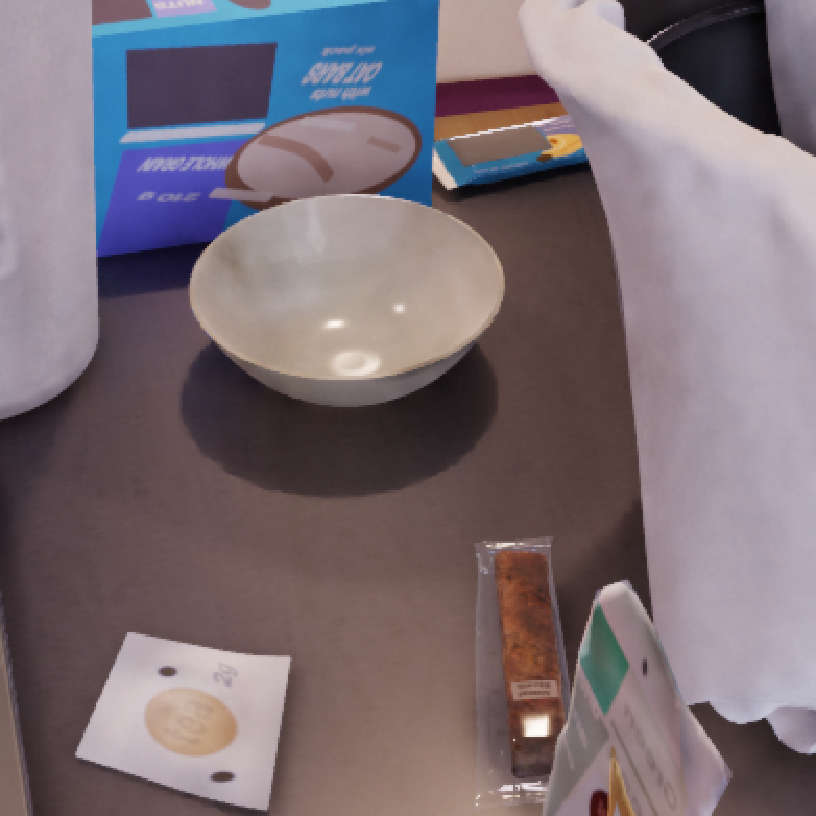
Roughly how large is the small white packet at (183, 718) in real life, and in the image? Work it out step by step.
Actual size: about 8.7 cm
Edges: (96, 705), (279, 734)
Apparent size = sqrt((279 - 96)^2 + (734 - 705)^2) = 185 px
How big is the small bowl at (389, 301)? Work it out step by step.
Actual size: about 16.4 cm
Edges: (190, 300), (502, 300)
Apparent size = 502 - 190 = 312 px
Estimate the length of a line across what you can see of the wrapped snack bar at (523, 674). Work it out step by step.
Actual size: about 4.3 cm
Edges: (475, 674), (567, 674)
Apparent size = 567 - 475 = 92 px
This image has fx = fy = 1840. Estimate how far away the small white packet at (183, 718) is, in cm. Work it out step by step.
Depth = focal length * actual size / apparent size = 1840 * 8.7 / 185 = 86.5 cm
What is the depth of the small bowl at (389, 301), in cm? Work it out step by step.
Depth = focal length * actual size / apparent size = 1840 * 16.4 / 312 = 96.7 cm
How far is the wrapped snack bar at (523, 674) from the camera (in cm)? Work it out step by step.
Depth = focal length * actual size / apparent size = 1840 * 4.3 / 92 = 86.0 cm
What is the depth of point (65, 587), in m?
0.891
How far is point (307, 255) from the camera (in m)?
1.034
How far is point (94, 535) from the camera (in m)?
0.918
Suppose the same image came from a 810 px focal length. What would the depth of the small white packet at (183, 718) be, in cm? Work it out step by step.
Depth = focal length * actual size / apparent size = 810 * 8.7 / 185 = 38.1 cm
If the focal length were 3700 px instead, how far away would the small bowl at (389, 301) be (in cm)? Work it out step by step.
Depth = focal length * actual size / apparent size = 3700 * 16.4 / 312 = 194.5 cm
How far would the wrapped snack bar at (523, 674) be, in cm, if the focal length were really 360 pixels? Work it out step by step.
Depth = focal length * actual size / apparent size = 360 * 4.3 / 92 = 16.8 cm
